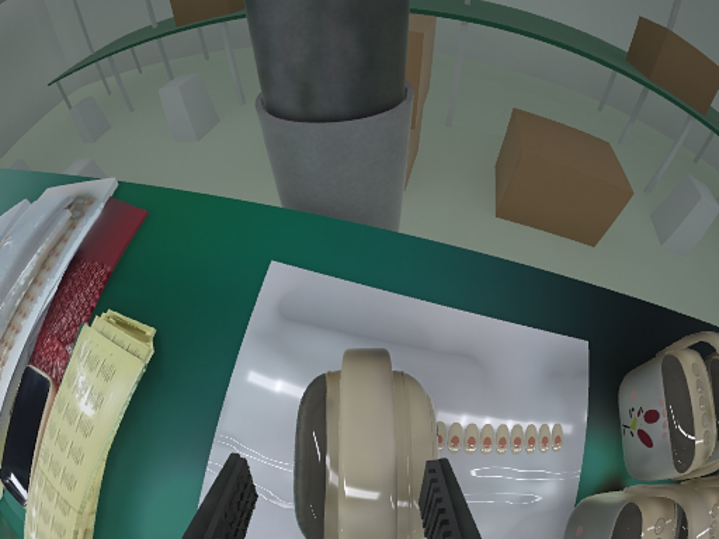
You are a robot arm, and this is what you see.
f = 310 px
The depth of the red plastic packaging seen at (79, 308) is 0.26 meters.
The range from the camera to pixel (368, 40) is 0.20 meters.
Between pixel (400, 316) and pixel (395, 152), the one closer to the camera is pixel (400, 316).
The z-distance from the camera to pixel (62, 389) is 0.18 meters.
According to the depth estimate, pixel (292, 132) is 0.27 meters from the camera.
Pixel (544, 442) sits 0.19 meters from the camera.
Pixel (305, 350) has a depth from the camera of 0.24 meters.
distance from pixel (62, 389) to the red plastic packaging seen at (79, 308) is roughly 0.12 meters
